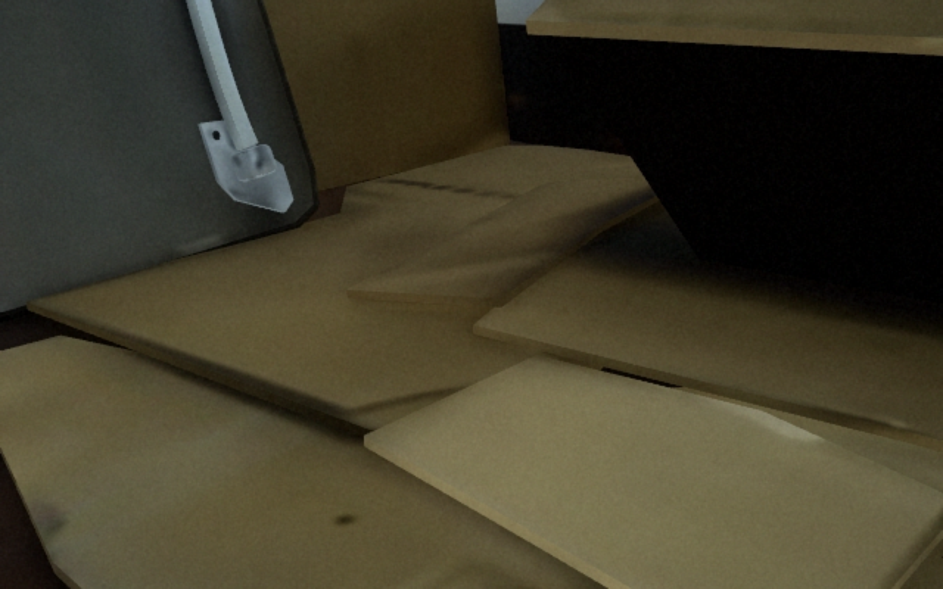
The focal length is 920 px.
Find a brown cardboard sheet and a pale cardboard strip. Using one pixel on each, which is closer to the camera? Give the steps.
Brown cardboard sheet: pixel (677, 308), depth ≈ 50.1 cm
Pale cardboard strip: pixel (659, 496), depth ≈ 33.6 cm
Comparison: 33.6 < 50.1
Answer: pale cardboard strip
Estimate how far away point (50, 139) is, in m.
0.560
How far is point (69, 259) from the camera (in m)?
0.566
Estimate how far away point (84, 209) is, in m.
0.573
